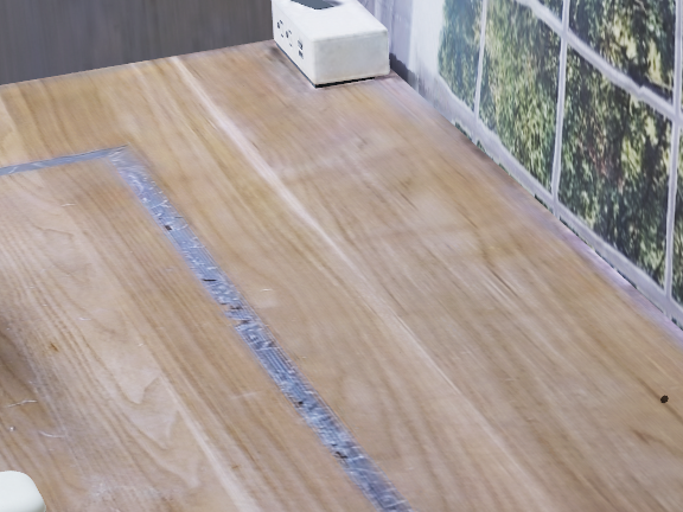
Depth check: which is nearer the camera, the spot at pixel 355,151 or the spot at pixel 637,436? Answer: the spot at pixel 637,436
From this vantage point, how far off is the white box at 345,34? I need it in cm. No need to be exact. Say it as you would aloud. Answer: two hundred twenty-seven centimetres
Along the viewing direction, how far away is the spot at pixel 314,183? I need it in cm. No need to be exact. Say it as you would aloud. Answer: two hundred eight centimetres
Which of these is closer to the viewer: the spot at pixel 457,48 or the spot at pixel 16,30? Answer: the spot at pixel 457,48
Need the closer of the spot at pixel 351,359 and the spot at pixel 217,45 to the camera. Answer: the spot at pixel 351,359
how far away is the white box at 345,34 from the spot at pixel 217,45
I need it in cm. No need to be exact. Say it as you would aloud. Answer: one hundred forty-four centimetres
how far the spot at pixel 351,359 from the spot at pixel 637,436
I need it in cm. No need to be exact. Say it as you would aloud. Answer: twenty-three centimetres
